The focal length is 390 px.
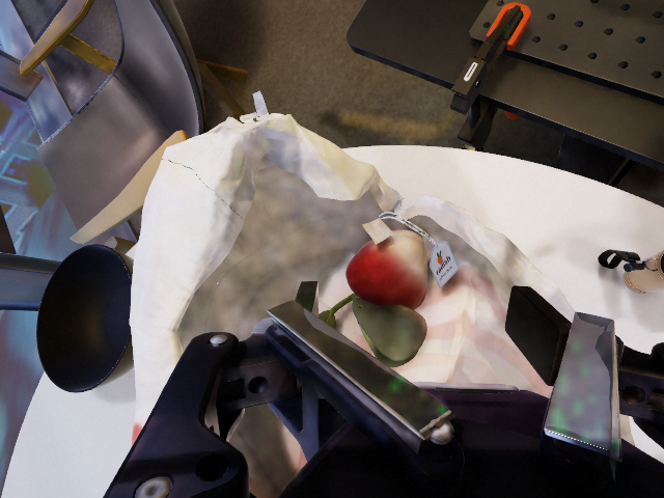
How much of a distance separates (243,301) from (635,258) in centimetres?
33.7

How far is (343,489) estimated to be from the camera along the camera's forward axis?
0.07 meters

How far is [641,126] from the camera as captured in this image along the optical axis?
33.5 centimetres

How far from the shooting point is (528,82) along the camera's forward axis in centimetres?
38.0

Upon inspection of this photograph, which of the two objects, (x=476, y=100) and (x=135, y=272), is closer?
(x=135, y=272)

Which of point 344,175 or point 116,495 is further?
point 344,175

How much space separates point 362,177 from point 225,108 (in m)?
1.08

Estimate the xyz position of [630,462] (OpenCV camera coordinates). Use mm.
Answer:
(59, 42, 77)

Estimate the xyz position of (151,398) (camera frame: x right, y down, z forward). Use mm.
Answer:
(-118, 98, 254)

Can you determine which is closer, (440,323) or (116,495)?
(116,495)

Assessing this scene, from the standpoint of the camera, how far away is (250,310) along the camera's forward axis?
41.7cm

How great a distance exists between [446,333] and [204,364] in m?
0.28

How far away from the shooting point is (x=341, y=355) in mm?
91

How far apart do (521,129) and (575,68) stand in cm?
79.6

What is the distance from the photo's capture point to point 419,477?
6.8cm

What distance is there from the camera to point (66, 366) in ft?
1.57

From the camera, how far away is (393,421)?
75 mm
